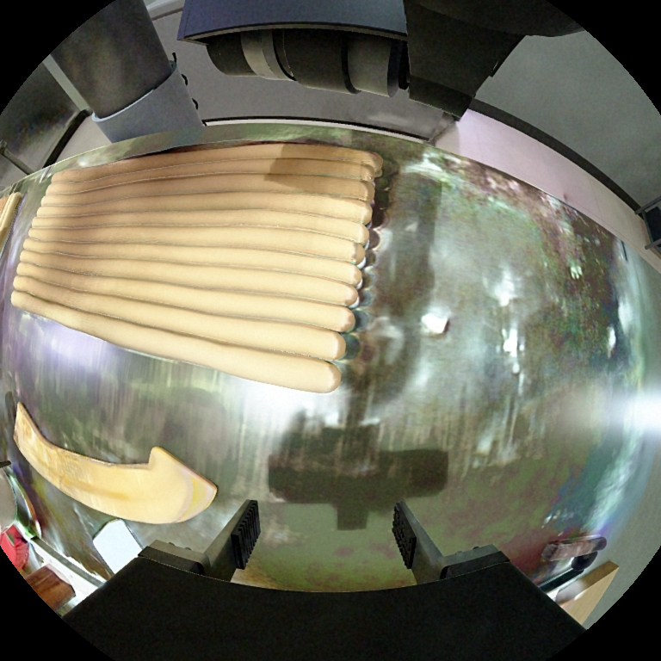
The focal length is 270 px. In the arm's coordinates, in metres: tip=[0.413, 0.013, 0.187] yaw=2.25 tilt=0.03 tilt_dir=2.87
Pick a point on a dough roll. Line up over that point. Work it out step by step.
Dough roll: at (209, 324)
Spot straight below the gripper: (324, 469)
Gap right in the picture ≈ -0.097 m
Gap up in the picture ≈ 0.127 m
Picture right, in the arm's axes = (cos(yaw), sin(yaw)) = (cos(2.25), sin(2.25)) = (-0.628, 0.778)
Picture up, in the arm's axes = (-sin(yaw), cos(yaw)) = (-0.778, -0.628)
Move = gap right * picture right + gap up * picture up = -0.097 * (-0.628, 0.778) + 0.127 * (-0.778, -0.628) = (-0.038, -0.155) m
Target = tip + move = (0.413, 0.013) + (-0.038, -0.155) = (0.375, -0.142) m
Length of the move = sqrt((-0.038)^2 + (-0.155)^2) = 0.160 m
Lined up before moving (within 0.02 m)? 0.160 >= 0.02, so no
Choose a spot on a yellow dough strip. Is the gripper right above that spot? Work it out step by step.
Yellow dough strip: at (85, 478)
Spot straight below the gripper: (324, 469)
Gap right in the picture ≈ -0.292 m
Gap up in the picture ≈ -0.057 m
Picture right, in the arm's axes = (cos(yaw), sin(yaw)) = (cos(2.25), sin(2.25)) = (-0.628, 0.778)
Picture up, in the arm's axes = (-sin(yaw), cos(yaw)) = (-0.778, -0.628)
Move = gap right * picture right + gap up * picture up = -0.292 * (-0.628, 0.778) + (-0.057) * (-0.778, -0.628) = (0.228, -0.191) m
Target = tip + move = (0.413, 0.013) + (0.228, -0.191) = (0.641, -0.178) m
Length of the move = sqrt(0.228^2 + (-0.191)^2) = 0.297 m
Lined up (within 0.02 m)? 0.297 >= 0.02, so no
